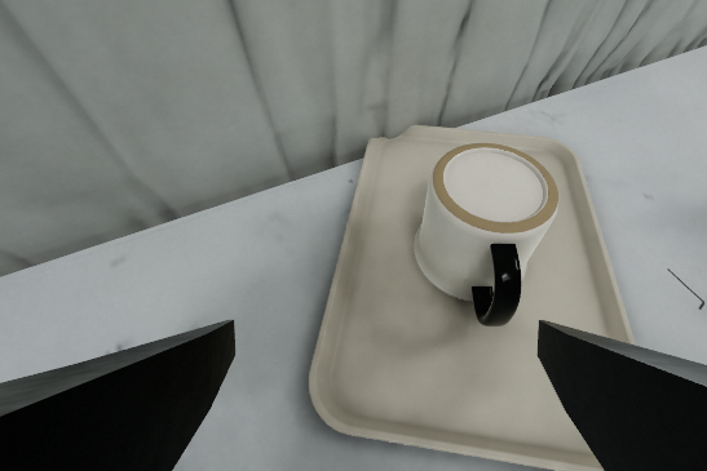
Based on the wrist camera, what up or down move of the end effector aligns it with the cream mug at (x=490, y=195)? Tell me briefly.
35 millimeters up.
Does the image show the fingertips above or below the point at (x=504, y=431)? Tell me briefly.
The fingertips appear above the point at (x=504, y=431) in the image.
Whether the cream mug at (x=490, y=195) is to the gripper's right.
Yes
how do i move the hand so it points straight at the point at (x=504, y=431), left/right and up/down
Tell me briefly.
Go 64 millimeters to the right and 89 millimeters down.
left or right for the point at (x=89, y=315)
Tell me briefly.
Left.
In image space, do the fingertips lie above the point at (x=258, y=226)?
No.
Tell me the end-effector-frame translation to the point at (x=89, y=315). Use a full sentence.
The gripper should go 190 millimeters to the left, 44 millimeters down and 128 millimeters forward.
